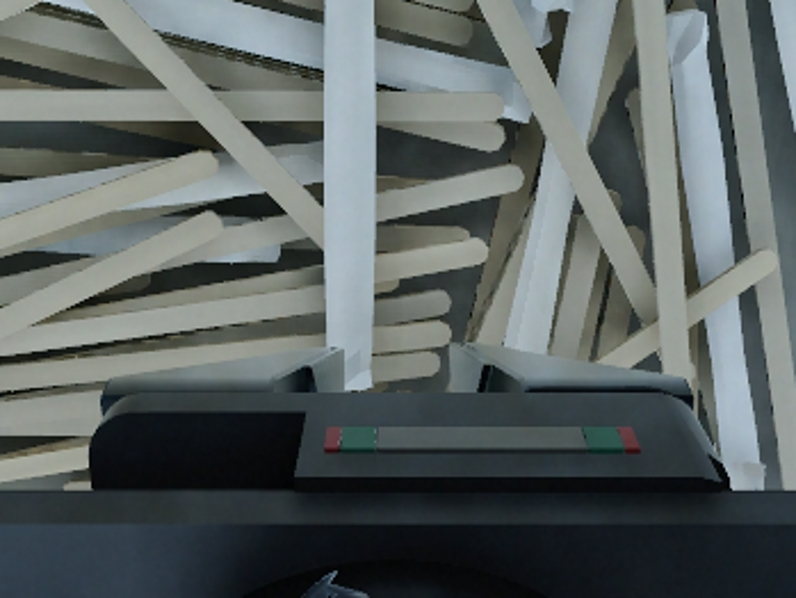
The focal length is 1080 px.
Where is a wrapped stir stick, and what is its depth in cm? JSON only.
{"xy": [345, 94], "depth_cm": 20.6}
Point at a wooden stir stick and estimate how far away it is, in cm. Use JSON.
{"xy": [550, 117], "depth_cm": 21.2}
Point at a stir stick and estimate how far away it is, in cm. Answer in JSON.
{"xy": [673, 357], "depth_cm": 23.1}
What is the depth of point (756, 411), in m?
0.250
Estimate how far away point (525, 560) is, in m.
0.104
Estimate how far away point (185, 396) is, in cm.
12.5
